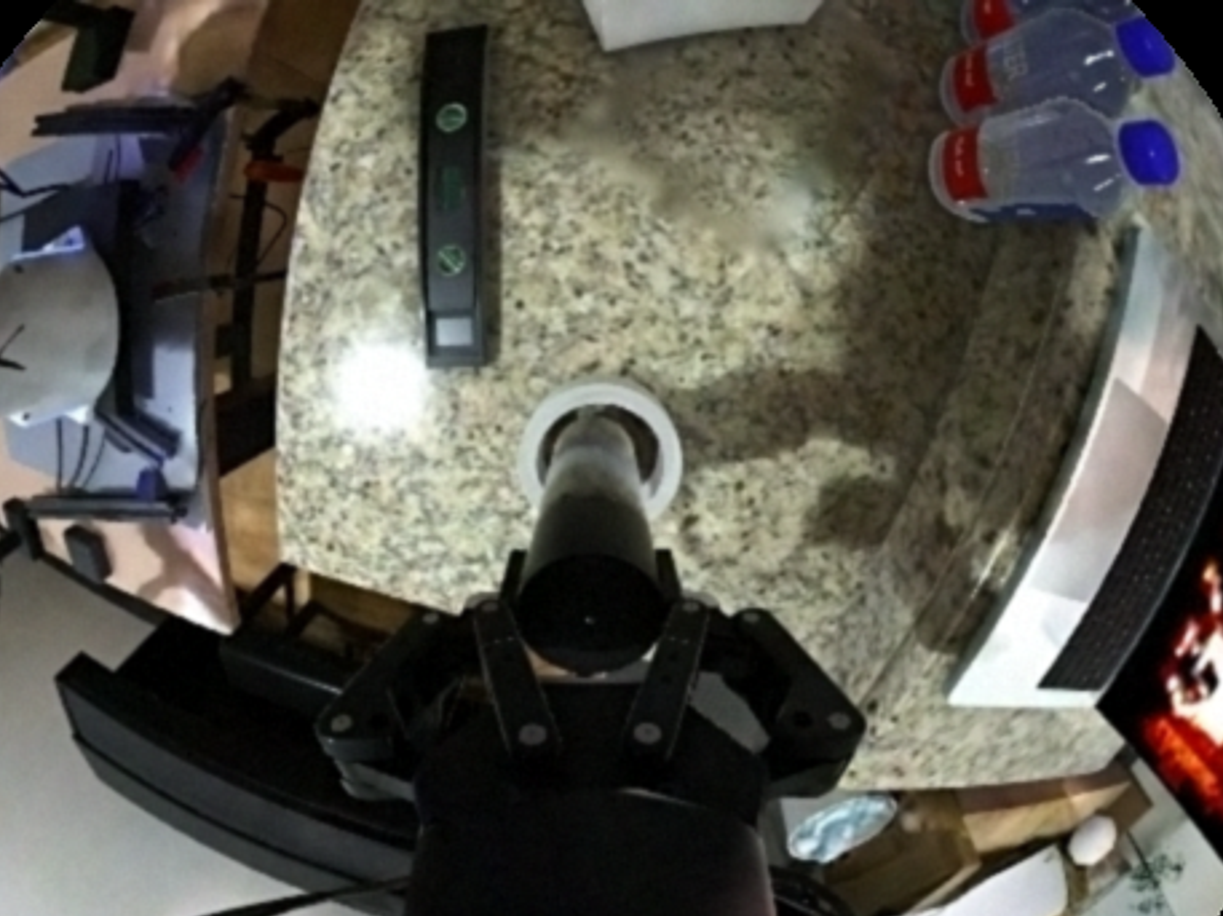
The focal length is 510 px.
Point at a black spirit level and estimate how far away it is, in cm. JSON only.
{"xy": [456, 135], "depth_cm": 23.5}
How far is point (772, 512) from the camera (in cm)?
34.7
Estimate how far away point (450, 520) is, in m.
0.359
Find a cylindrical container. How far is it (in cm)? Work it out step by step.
Pixel: (600, 459)
Edges: (548, 470), (639, 474)
Span in pixels = √((639 − 548)² + (474 − 470)²) = 91 px
Actual span ≈ 4.4 cm
Distance from the camera = focal length × actual span / span in pixels = 510 × 4.4 / 91 = 24.7 cm
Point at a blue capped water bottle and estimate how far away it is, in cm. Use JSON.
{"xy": [978, 178], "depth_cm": 18.8}
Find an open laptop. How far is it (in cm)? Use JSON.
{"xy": [1165, 478], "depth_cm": 18.1}
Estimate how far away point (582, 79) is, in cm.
23.0
